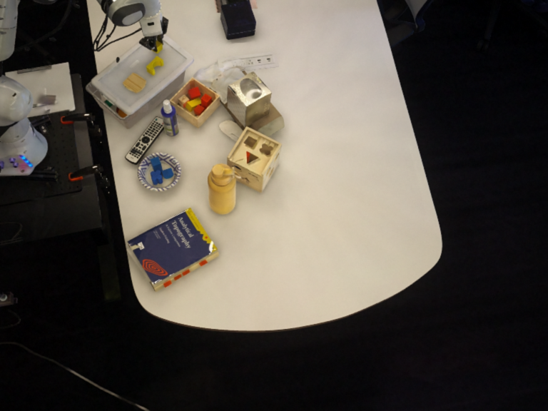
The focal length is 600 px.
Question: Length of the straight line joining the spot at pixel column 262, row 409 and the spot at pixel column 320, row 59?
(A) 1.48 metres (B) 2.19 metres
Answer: A

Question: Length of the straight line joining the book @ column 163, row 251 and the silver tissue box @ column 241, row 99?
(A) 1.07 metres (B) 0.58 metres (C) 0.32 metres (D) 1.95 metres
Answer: B

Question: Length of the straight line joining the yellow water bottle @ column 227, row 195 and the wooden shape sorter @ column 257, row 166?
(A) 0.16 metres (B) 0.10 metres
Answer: A

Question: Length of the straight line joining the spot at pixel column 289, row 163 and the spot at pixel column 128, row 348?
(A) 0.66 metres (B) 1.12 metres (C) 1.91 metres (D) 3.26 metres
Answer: B

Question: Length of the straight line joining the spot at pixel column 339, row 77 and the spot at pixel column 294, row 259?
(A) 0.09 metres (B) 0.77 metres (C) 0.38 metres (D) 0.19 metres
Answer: B

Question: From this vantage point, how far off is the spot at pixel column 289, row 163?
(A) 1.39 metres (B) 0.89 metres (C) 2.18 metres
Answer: C

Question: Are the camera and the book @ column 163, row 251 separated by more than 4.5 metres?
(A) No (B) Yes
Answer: A

